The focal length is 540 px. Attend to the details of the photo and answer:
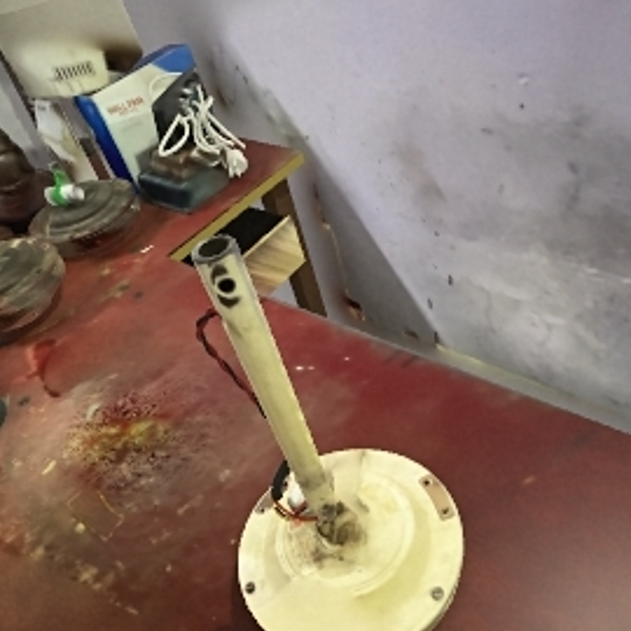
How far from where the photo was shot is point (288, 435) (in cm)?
34.2

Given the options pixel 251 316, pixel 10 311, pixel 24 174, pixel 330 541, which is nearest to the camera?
pixel 251 316

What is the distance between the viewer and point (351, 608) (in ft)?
1.32

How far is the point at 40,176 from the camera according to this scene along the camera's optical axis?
4.251 ft

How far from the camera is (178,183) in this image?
1.17 m

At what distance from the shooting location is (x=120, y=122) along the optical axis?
3.975 ft

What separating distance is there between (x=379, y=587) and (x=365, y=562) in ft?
0.08

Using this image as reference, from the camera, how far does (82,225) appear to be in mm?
1104

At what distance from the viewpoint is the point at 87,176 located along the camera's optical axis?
134.4 centimetres

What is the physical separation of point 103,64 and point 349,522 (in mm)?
1061

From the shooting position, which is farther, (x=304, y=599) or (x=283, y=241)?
(x=283, y=241)

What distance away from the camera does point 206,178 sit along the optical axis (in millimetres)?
1178

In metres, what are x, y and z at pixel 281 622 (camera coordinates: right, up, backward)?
(-0.030, -0.265, -0.418)

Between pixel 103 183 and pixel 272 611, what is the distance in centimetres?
99.1

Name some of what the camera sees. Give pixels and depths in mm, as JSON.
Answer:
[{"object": "off-white rounded cylinder", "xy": [45, 45], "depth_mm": 1134}, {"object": "cream fan motor", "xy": [393, 585], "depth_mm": 408}, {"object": "grey fan motor", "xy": [73, 213], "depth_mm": 1113}]

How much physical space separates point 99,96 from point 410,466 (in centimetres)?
98.2

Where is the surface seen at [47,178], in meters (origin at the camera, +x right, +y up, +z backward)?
(-0.563, 0.260, -1.299)

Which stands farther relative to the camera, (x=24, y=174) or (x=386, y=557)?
(x=24, y=174)
